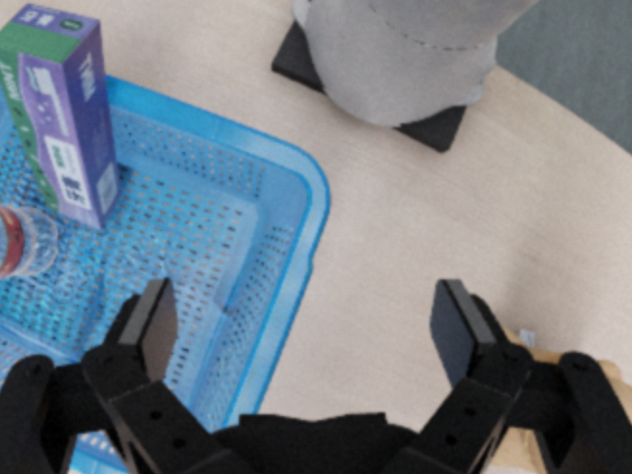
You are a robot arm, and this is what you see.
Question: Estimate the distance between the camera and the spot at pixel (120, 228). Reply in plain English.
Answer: Around 39.8 cm.

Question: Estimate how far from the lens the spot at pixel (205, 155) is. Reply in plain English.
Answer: Roughly 34.2 cm from the viewpoint.

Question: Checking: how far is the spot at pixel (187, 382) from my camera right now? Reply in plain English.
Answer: Looks like 40.3 cm.

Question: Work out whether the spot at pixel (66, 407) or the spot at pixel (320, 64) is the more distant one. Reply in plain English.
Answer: That's the spot at pixel (320, 64).

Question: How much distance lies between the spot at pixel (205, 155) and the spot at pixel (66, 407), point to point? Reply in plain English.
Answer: The distance is about 26.1 cm.

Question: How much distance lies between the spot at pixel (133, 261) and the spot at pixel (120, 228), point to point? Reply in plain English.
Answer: Just about 3.1 cm.

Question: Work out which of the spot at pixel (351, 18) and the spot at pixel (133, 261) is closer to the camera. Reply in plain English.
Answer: Should be the spot at pixel (351, 18).

